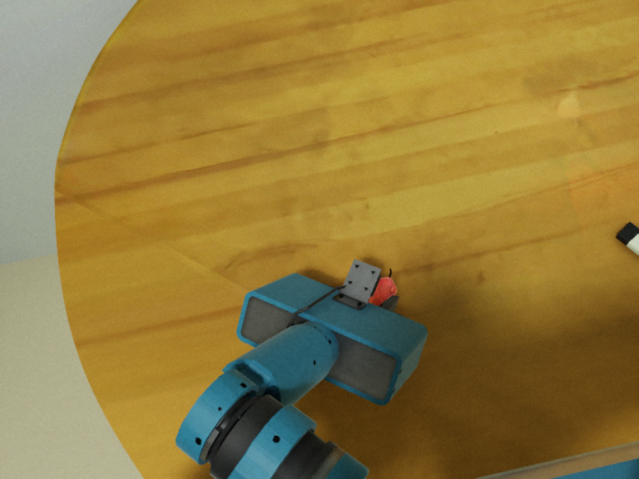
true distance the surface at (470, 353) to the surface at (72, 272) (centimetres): 46.4
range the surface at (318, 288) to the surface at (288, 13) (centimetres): 51.8
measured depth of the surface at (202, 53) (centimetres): 90.0
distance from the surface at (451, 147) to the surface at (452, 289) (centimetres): 19.5
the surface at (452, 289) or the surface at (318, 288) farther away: surface at (452, 289)
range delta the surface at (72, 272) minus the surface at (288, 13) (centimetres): -18.3
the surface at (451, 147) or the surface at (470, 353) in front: surface at (470, 353)
